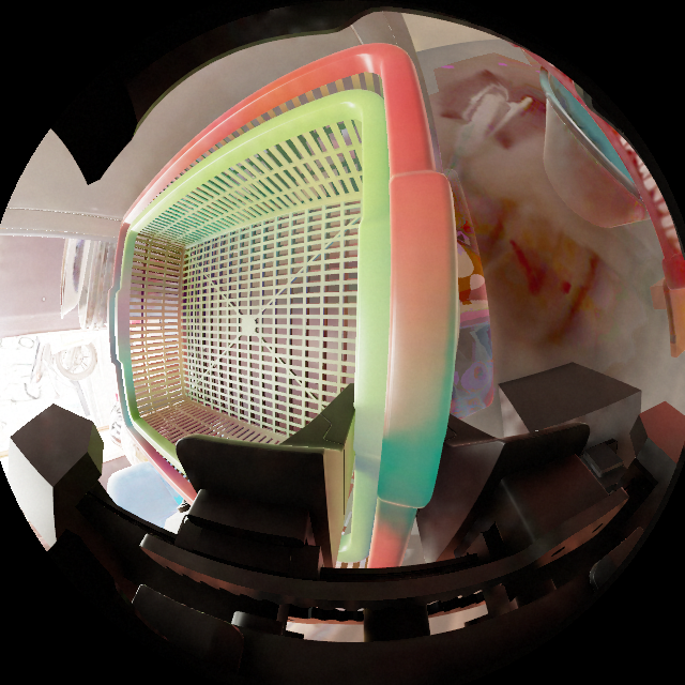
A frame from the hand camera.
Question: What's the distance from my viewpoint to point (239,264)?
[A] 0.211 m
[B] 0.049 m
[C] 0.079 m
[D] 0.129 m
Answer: A

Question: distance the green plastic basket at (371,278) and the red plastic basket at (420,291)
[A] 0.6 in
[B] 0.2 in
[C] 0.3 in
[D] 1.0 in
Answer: D

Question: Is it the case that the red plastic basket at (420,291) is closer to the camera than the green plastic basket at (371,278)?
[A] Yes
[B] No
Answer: A

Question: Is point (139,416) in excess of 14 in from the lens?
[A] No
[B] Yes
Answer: A

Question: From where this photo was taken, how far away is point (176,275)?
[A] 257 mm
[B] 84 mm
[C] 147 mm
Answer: A

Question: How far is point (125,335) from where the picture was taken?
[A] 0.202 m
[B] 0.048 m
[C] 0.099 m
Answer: A

